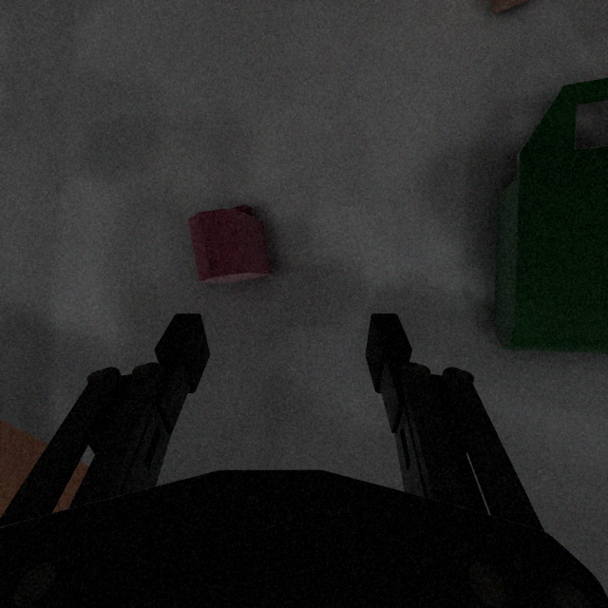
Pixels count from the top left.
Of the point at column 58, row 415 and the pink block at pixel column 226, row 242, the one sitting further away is the point at column 58, row 415.
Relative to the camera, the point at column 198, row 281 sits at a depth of 18.0 cm.
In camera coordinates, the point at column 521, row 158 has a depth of 10.6 cm.
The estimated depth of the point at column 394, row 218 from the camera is 14.5 cm.
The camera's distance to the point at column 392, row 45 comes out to 14.0 cm.
